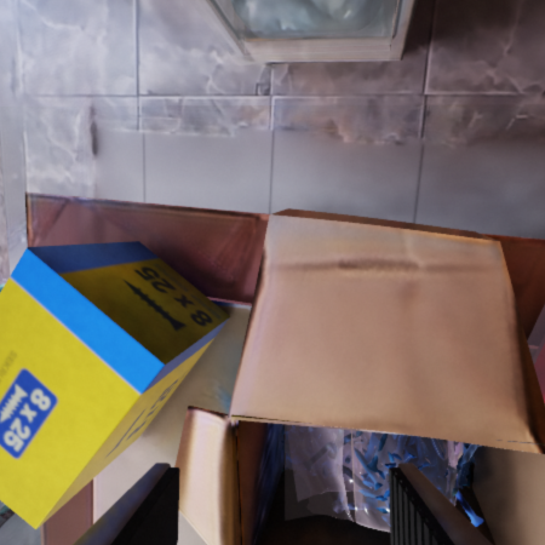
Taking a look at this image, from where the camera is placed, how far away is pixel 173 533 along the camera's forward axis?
0.304ft

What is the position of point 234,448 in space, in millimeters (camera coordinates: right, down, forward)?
(-18, 87, 171)

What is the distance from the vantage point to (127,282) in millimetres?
221

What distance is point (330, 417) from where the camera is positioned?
0.161 m

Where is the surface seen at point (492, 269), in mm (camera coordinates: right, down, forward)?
(117, -1, 180)

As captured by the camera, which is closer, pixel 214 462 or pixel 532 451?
pixel 532 451

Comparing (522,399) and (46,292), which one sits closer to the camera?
(522,399)

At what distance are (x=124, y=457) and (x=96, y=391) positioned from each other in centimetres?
16.5

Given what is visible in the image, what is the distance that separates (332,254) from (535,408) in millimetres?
119

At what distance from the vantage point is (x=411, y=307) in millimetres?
179

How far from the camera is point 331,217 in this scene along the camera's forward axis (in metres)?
0.217

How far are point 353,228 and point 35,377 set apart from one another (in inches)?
7.74

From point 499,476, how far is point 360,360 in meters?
0.121

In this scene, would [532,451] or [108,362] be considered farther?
[108,362]

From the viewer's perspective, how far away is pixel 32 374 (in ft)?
0.650

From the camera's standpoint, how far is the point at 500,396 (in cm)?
15.2

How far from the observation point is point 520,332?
6.46 inches
